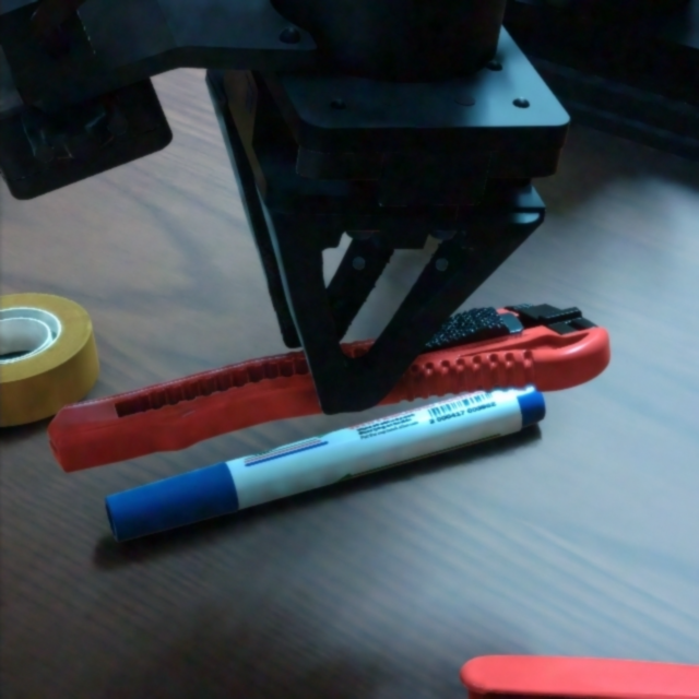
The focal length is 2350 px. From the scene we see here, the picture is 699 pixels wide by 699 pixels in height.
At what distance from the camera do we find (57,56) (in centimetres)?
52.8

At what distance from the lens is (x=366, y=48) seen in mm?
545

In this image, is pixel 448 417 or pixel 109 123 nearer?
pixel 109 123

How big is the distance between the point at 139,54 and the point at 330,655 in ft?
0.652

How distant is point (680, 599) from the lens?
662mm

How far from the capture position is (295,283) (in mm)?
570

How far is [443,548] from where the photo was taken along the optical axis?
0.691 m

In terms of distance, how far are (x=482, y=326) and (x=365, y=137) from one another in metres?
0.110

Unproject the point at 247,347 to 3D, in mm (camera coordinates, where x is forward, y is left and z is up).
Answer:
(793, 34, 1)

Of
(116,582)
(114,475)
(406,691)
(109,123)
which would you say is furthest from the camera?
(114,475)

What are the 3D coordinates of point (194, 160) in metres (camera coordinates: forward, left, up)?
(0.908, 0.060, 0.073)

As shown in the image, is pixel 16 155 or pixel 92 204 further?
pixel 92 204

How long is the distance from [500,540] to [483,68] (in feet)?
0.589

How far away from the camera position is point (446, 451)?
73.2 centimetres

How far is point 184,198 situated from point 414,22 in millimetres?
351

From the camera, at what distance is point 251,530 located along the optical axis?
70.8 centimetres

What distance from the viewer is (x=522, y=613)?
2.177ft
